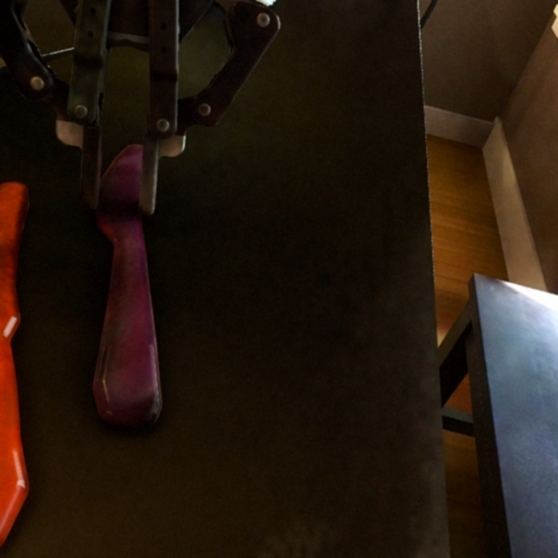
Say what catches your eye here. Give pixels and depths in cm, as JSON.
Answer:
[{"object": "purple knife", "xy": [135, 384], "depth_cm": 19.9}]

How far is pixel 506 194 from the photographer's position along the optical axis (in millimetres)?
1696

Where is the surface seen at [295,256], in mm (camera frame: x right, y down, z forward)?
(8, -11, 276)

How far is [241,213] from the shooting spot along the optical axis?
29.3cm

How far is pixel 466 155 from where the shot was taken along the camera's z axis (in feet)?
6.510

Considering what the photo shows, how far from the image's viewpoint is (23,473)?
17.1 cm

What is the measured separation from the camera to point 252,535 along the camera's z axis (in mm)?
177

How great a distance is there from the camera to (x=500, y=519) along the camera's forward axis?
0.550 m

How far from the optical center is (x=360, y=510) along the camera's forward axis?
190 mm

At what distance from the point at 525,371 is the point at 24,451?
2.085ft

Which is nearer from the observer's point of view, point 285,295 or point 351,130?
point 285,295

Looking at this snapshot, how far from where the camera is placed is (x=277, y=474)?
7.62 inches

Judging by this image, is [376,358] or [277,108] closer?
[376,358]

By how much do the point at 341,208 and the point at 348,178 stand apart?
33 millimetres

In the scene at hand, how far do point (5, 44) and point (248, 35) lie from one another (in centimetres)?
10.2

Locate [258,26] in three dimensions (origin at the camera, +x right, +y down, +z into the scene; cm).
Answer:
(-0.9, -11.2, 24.6)

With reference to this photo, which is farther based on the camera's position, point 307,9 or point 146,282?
point 307,9

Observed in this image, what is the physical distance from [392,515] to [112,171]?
0.213 meters
